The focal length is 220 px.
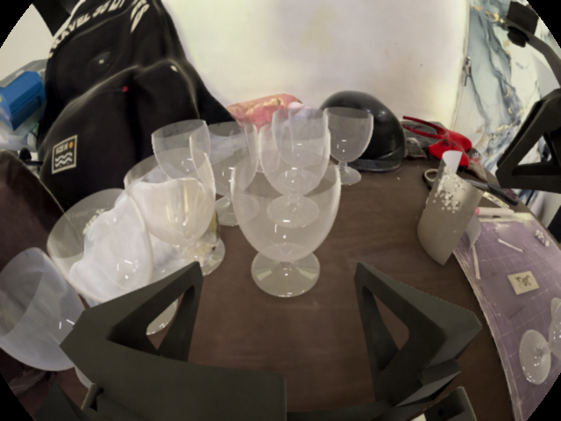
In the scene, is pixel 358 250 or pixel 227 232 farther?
pixel 227 232

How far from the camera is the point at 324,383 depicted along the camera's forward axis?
124 mm

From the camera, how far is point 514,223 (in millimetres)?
241

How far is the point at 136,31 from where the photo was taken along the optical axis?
0.826ft

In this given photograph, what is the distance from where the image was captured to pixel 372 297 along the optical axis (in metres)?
0.11

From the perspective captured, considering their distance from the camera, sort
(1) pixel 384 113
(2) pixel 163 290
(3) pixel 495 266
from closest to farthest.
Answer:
1. (2) pixel 163 290
2. (3) pixel 495 266
3. (1) pixel 384 113

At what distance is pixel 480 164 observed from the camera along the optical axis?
0.39 m

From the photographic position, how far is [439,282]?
183 millimetres

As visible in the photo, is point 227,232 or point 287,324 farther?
point 227,232

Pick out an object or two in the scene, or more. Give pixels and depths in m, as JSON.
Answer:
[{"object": "curled white sheet", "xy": [442, 220], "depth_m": 0.188}, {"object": "clear goblet", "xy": [274, 224], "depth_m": 0.126}]

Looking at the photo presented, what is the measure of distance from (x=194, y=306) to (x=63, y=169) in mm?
332

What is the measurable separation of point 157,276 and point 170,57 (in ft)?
1.17

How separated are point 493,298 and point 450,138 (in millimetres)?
397

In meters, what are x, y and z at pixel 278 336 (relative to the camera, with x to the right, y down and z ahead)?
(-0.002, 0.099, 0.157)

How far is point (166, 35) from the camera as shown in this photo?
28.3 cm

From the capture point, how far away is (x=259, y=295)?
188 millimetres

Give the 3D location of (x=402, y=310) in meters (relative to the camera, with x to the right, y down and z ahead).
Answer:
(0.047, 0.038, 0.070)

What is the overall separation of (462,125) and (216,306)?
0.85m
